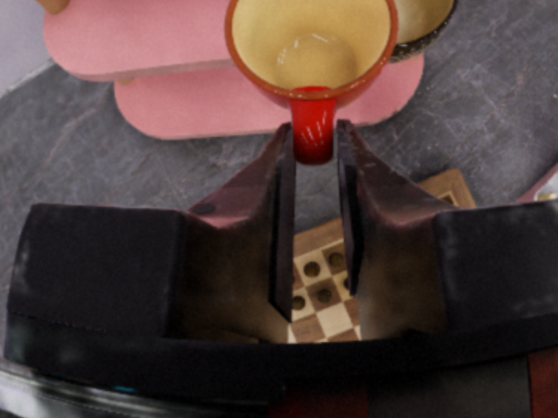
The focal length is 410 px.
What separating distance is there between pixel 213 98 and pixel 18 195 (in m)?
0.336

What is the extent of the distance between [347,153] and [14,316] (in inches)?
3.59

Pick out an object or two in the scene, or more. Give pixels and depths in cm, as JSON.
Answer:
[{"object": "red cup", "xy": [323, 3], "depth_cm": 16.7}]

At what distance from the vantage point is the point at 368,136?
18.35 inches

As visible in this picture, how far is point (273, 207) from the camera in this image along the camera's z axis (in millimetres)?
98

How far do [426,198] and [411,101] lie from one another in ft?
1.403

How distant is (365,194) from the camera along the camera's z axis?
0.280ft

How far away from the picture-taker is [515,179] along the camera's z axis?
0.435 m

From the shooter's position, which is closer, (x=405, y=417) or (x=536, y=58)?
(x=405, y=417)

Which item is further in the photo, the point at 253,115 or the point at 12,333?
the point at 253,115

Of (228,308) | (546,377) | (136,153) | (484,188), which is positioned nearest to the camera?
(546,377)

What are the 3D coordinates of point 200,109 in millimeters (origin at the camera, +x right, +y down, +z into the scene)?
(-95, -116, 467)

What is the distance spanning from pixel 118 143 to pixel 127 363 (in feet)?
1.721

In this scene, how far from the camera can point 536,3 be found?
17.93 inches

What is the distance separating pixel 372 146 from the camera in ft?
1.522

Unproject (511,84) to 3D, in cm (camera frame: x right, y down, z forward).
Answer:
(30.1, -15.4, 44.9)

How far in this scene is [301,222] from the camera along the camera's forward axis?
0.464 m

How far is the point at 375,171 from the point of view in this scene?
96mm
